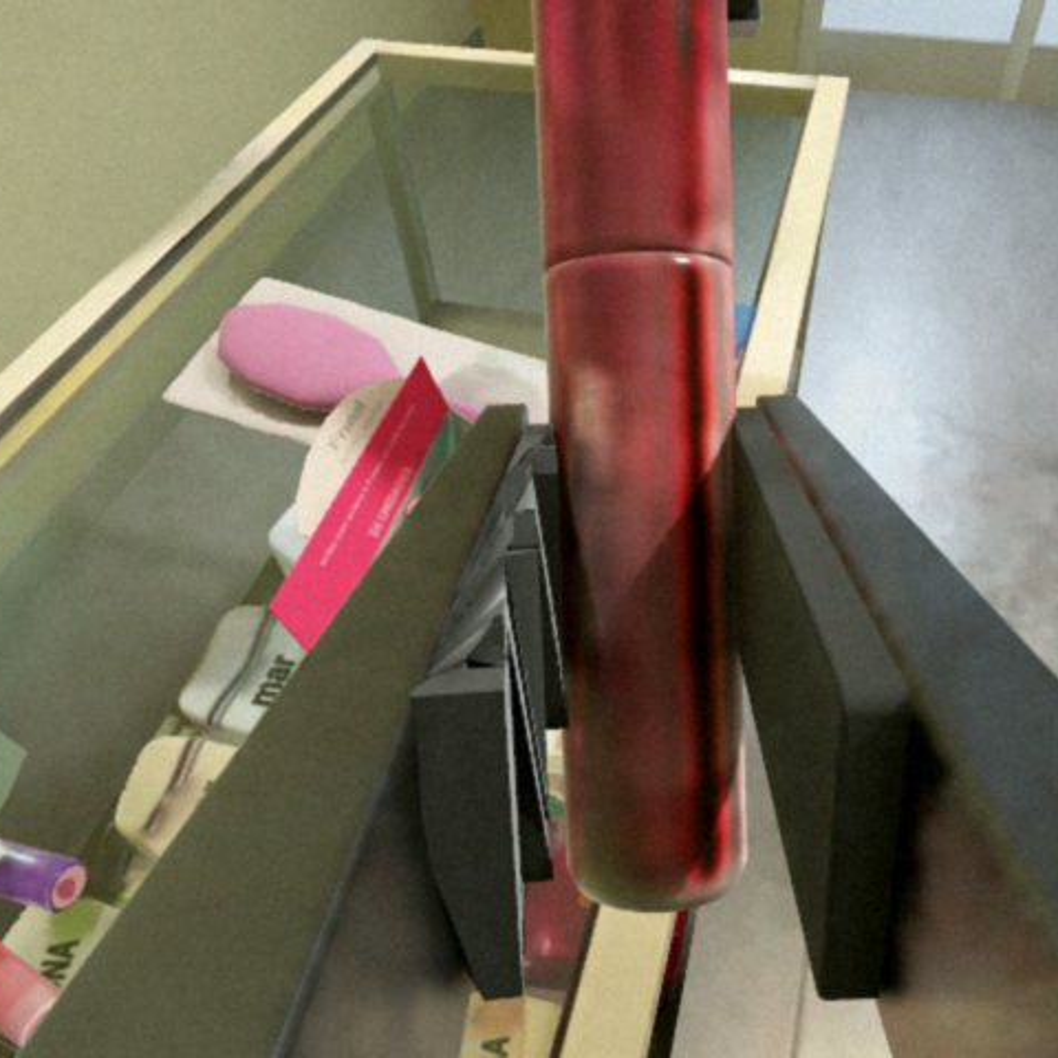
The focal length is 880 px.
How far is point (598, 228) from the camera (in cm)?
7.1
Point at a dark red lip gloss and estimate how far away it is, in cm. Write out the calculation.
Location: (688, 757)
Endpoints: (637, 251), (654, 912)
Span in pixels = √((654 - 637)² + (912 - 251)²) = 661 px
Physical span ≈ 5.5 cm
Distance from the camera = focal length × physical span / span in pixels = 880 × 5.5 / 661 = 7.3 cm
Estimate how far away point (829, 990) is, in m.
0.045
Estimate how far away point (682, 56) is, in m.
0.070
